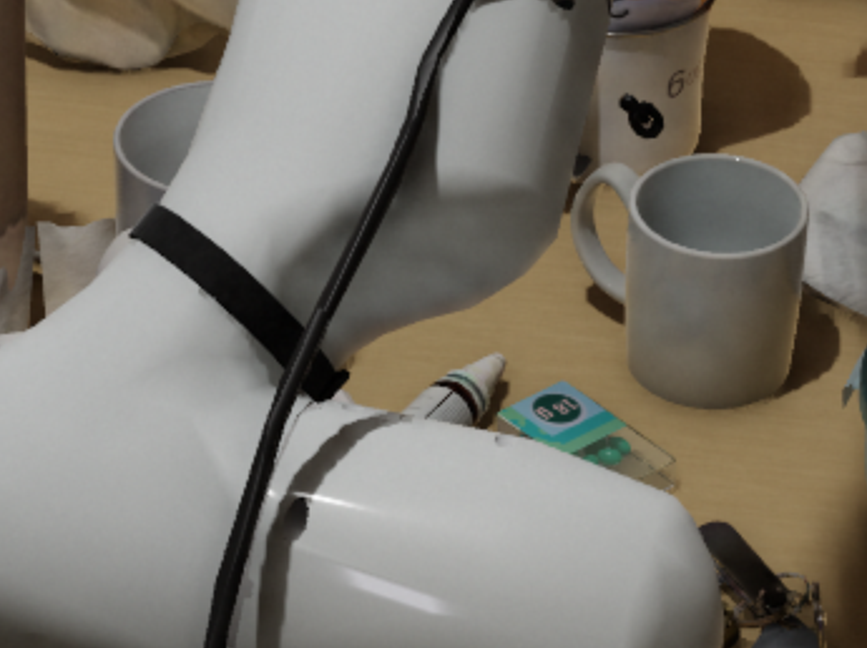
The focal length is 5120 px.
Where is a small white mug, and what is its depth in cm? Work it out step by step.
Position in the image: (745, 259)
Endpoints: (689, 156), (689, 406)
Span in the image = 406 − 156 = 250 px
Actual span ≈ 10.8 cm
Depth = focal length × actual span / span in the image = 5120 × 10.8 / 250 = 221.2 cm
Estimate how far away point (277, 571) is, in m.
1.444
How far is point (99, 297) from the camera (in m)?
1.492
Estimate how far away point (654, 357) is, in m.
2.194
